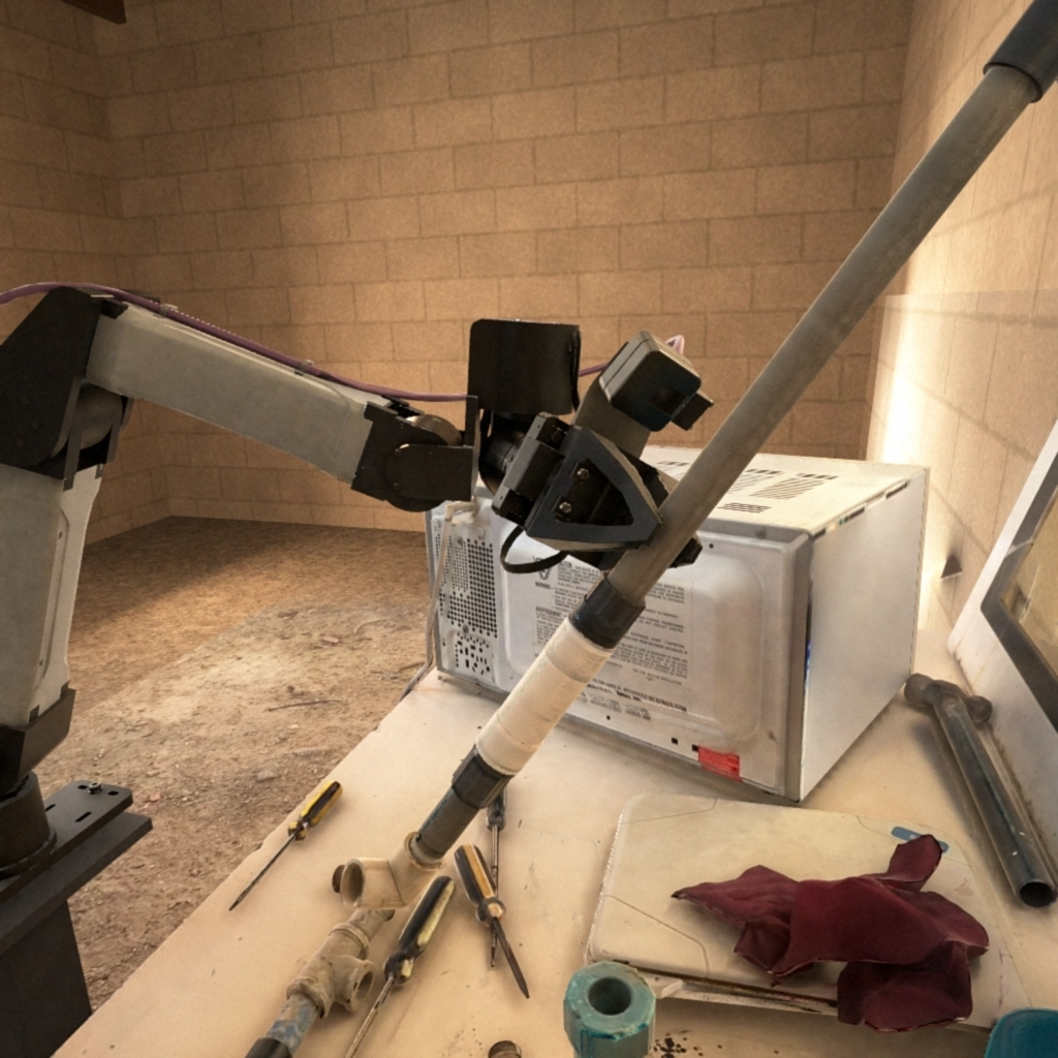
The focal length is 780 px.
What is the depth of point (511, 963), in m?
0.540
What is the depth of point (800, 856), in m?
0.605
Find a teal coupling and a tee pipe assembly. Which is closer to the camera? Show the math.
Teal coupling: pixel (623, 1025), depth ≈ 37.4 cm
Tee pipe assembly: pixel (329, 976), depth ≈ 51.5 cm
Comparison: 37.4 < 51.5
Closer to the camera: teal coupling
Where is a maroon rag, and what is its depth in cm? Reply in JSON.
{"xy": [906, 943], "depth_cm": 46.0}
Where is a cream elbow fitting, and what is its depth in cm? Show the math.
Location: (373, 881)
Edge pixels: (383, 858), (405, 906)
Size in the image = √((405 - 383)² + (906 - 858)²) = 53 px
Physical size ≈ 3.0 cm
Distance = focal length × physical size / size in the image = 780 × 3.0 / 53 = 44.2 cm
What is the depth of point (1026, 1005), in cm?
46.6
